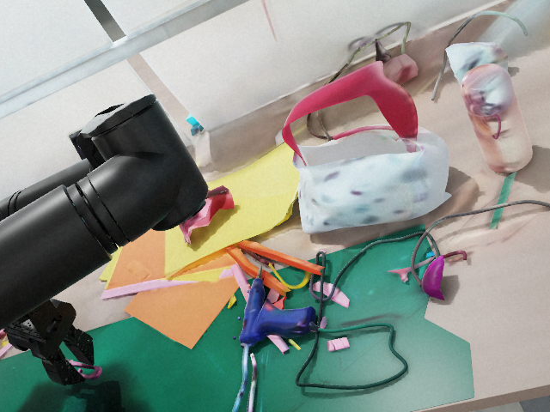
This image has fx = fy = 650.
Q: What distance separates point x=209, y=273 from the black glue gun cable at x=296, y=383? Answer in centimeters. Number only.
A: 31.2
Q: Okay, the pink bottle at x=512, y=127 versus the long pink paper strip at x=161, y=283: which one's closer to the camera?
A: pink bottle
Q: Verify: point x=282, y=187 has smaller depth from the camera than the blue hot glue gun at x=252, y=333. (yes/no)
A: no
